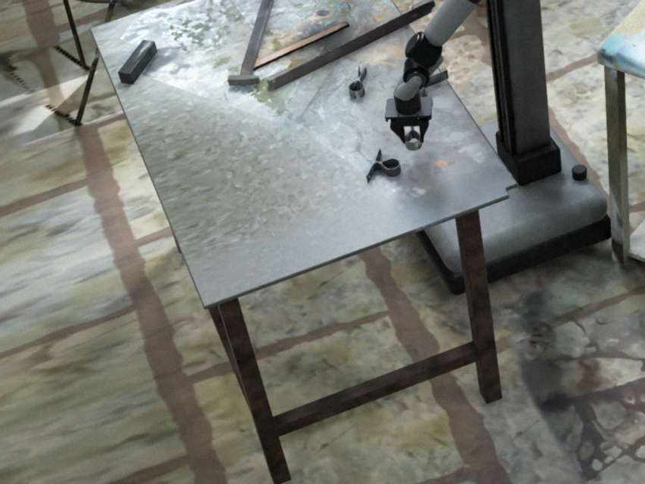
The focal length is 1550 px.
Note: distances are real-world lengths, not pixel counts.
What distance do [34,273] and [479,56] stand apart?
1.56 meters

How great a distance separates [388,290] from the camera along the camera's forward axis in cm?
431.2

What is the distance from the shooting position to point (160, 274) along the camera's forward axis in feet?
14.77

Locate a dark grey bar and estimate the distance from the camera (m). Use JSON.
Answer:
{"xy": [134, 72], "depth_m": 3.880}

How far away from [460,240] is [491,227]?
1.833 feet

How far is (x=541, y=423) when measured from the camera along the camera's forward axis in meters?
3.90

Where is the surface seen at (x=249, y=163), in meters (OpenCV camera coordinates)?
(-0.169, -0.182, 3.604)

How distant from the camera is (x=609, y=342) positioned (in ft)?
13.30

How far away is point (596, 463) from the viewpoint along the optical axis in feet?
12.44

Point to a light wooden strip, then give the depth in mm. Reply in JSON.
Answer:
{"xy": [339, 27], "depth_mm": 3900}

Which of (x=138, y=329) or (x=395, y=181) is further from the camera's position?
(x=138, y=329)

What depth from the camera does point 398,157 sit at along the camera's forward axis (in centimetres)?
353.6

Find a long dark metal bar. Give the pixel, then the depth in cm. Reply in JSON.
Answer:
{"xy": [292, 76], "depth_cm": 378.5}

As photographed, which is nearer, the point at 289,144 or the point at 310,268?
the point at 310,268

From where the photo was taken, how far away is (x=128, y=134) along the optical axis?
4.98 meters

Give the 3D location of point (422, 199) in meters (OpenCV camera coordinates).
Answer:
(0.221, -0.095, 3.427)

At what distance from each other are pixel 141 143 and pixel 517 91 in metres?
1.00

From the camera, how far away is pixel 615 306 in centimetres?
413.7

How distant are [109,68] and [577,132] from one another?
1.48 metres

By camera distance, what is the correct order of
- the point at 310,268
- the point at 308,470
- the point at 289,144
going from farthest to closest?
the point at 308,470
the point at 289,144
the point at 310,268
